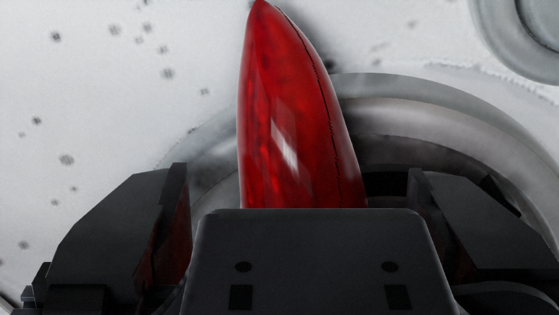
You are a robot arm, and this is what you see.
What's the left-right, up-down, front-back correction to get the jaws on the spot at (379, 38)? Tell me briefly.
I'd say 2.0 centimeters right, 3.3 centimeters up and 2.4 centimeters forward.
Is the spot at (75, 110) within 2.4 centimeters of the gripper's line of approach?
no
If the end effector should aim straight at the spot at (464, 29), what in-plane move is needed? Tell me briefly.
It needs 4.1 centimeters right and 3.6 centimeters up.
